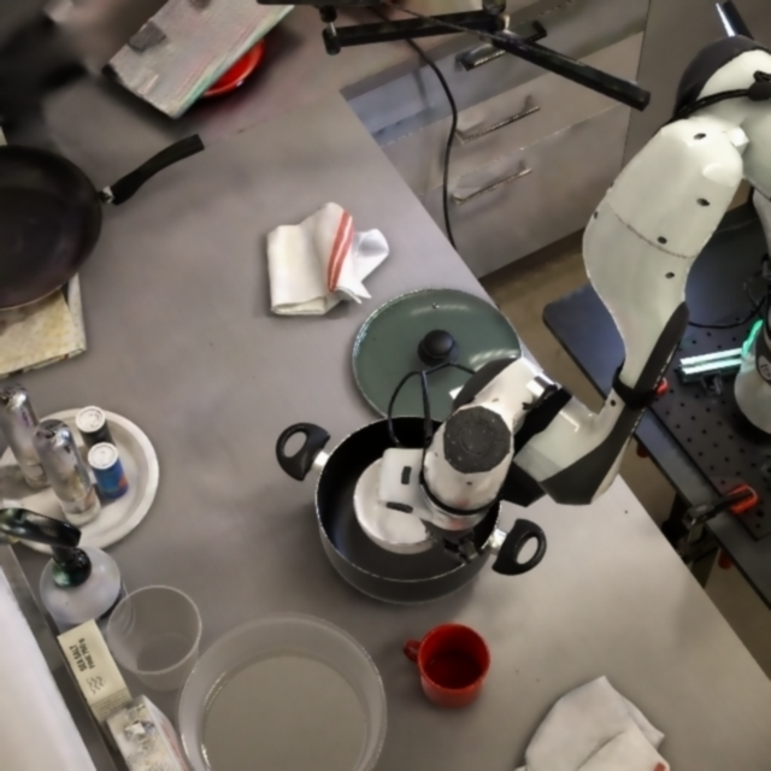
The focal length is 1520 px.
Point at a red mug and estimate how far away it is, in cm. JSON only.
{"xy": [455, 667], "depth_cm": 196.8}
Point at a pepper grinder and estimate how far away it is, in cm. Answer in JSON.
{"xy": [83, 507], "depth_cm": 205.0}
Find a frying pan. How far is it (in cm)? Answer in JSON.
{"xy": [64, 200], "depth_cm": 237.7}
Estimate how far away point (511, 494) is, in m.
1.71
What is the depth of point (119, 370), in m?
2.22
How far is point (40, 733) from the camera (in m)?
1.15
